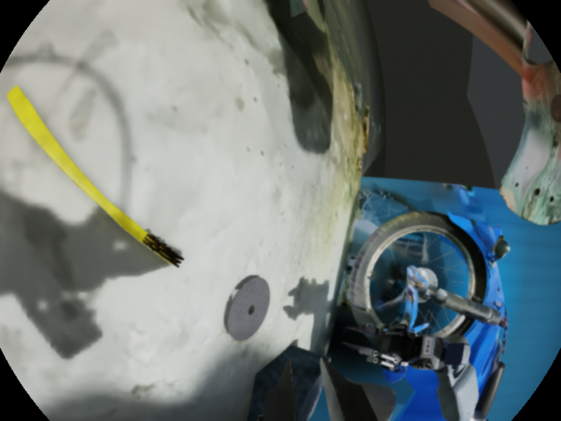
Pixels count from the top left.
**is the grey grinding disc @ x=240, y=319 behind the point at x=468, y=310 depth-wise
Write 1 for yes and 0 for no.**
0

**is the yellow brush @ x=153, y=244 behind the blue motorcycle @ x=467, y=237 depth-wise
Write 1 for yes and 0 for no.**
0

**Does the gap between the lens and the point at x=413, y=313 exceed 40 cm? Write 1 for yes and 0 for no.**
1

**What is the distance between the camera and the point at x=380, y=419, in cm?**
44.6

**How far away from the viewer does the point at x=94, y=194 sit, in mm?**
113

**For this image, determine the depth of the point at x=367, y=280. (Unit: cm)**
73.4

